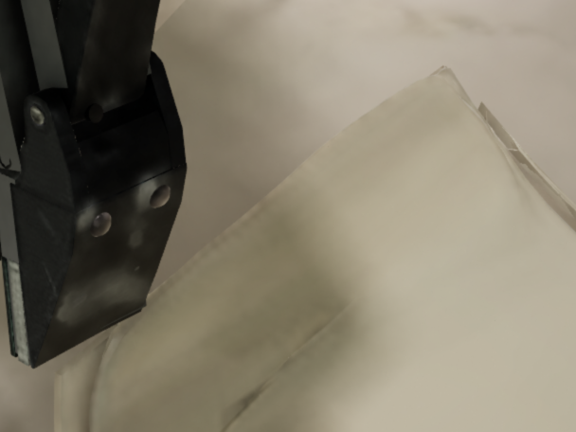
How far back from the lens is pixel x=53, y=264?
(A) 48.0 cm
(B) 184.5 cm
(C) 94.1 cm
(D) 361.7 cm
A
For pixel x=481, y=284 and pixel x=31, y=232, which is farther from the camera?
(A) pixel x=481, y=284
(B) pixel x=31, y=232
A
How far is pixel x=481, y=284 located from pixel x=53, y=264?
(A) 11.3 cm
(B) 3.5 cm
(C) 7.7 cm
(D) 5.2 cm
A
